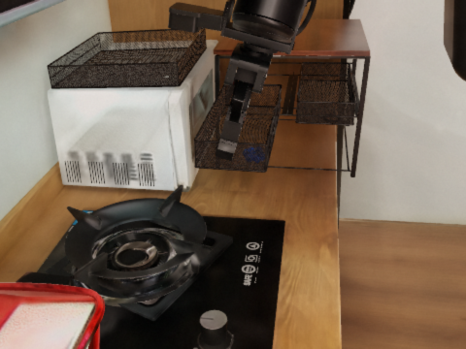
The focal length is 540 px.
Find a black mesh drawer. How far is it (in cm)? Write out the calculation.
Position in the image: (323, 104)
Endpoints: (297, 93), (355, 93)
Size in pixels = 355 - 297 = 58 px
Real size ≈ 12.5 cm
Depth = focal length × real size / size in pixels = 540 × 12.5 / 58 = 116.4 cm
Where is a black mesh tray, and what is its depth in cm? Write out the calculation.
Position in the image: (165, 54)
Endpoints: (54, 60), (199, 57)
Size in pixels = √((199 - 54)² + (60 - 57)²) = 145 px
Real size ≈ 31.2 cm
Depth = focal length × real size / size in pixels = 540 × 31.2 / 145 = 116.2 cm
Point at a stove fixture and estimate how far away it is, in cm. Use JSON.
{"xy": [128, 211], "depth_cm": 99.5}
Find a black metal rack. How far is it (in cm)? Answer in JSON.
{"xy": [360, 103], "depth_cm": 106.4}
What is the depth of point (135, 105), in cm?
105.9
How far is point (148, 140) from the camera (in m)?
1.09
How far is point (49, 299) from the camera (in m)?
0.55
